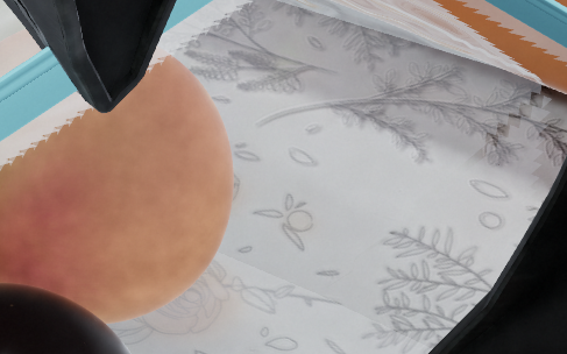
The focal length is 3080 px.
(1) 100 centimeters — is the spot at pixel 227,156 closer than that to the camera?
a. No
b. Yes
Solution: b
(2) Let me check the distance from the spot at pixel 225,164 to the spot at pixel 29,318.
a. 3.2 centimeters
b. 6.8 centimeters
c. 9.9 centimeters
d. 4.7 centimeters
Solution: c
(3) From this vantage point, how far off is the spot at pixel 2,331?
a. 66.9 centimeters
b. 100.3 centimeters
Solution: a
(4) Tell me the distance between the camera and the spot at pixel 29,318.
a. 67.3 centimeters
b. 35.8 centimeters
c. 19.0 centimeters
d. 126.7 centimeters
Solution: a
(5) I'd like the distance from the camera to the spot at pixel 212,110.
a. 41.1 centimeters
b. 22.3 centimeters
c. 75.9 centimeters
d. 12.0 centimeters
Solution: c
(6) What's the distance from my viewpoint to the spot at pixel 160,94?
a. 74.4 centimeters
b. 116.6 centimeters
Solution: a
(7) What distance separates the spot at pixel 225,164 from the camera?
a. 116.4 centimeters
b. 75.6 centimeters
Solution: b
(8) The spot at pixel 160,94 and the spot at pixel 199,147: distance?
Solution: 1.6 centimeters
